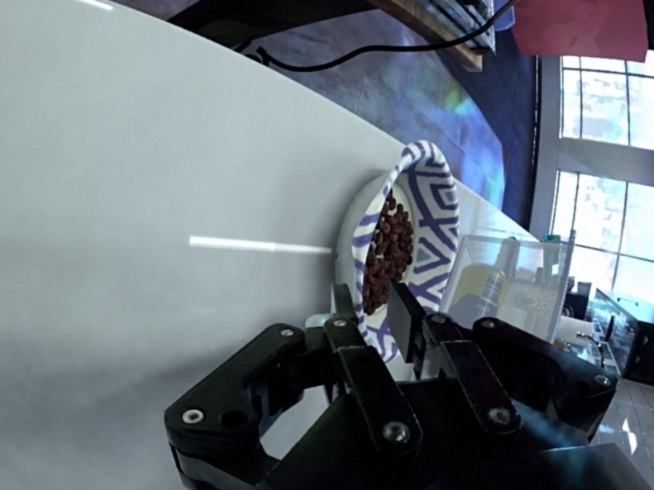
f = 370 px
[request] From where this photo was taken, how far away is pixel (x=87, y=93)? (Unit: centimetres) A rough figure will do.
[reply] 10
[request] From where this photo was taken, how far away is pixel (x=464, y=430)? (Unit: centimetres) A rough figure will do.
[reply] 8
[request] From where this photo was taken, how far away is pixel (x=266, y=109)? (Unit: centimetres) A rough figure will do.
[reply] 16
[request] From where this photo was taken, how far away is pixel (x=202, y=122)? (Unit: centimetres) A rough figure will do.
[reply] 14
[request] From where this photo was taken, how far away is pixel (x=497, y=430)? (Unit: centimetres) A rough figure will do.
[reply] 7
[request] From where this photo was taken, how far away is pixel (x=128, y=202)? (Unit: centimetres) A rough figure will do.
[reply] 12
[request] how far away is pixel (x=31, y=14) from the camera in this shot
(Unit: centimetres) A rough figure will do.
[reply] 8
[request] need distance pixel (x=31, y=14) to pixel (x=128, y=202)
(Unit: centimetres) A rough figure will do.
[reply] 8
